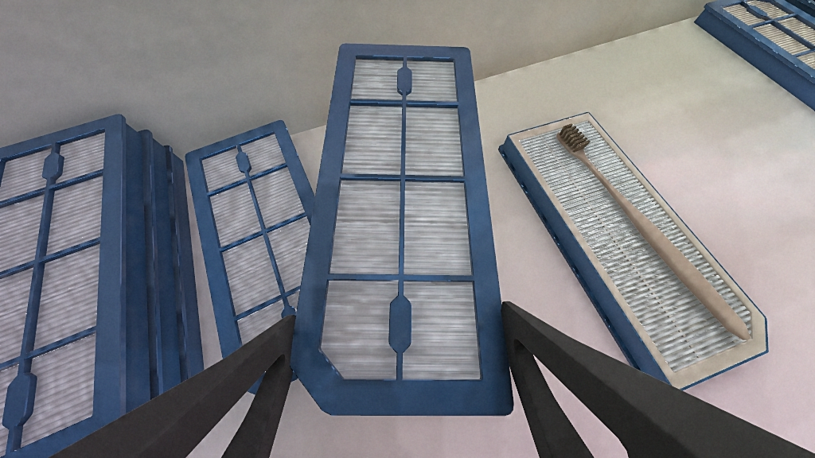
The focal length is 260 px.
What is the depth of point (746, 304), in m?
0.166
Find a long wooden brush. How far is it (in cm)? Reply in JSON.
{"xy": [732, 326], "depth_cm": 15.3}
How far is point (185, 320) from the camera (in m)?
0.170
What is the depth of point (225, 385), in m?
0.067
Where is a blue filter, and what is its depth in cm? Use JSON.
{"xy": [411, 303], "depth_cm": 11.6}
